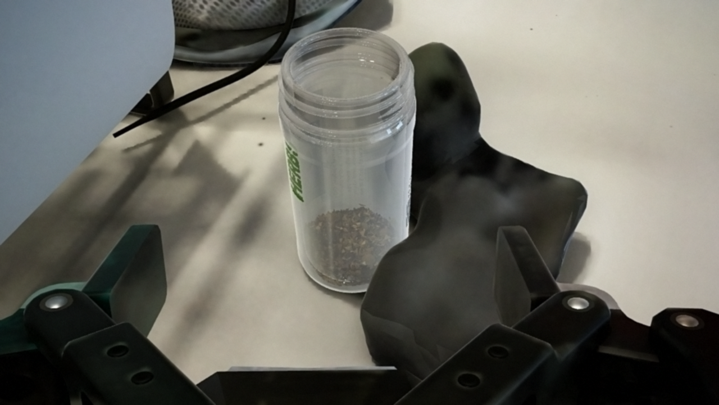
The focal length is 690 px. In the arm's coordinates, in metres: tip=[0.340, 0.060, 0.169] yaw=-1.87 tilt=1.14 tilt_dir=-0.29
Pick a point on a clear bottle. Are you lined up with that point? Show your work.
Clear bottle: at (348, 171)
Where the gripper would land if lowered straight down: (342, 393)
Offset right in the picture: about 0.004 m
Offset up in the picture: about 0.043 m
Picture right, in the arm's axes = (cos(yaw), sin(yaw)) = (cos(-1.87), sin(-1.87)) = (-0.295, -0.956)
Picture up, in the arm's axes = (-sin(yaw), cos(yaw)) = (0.956, -0.295)
Move = offset right * picture right + offset up * picture up = 0.004 * (-0.295, -0.956) + 0.043 * (0.956, -0.295) = (0.040, -0.017) m
Target = tip + move = (0.340, 0.060) + (0.040, -0.017) = (0.380, 0.043) m
Length of the move = sqrt(0.040^2 + (-0.017)^2) = 0.043 m
Lined up (within 0.02 m)? 0.043 >= 0.02, so no
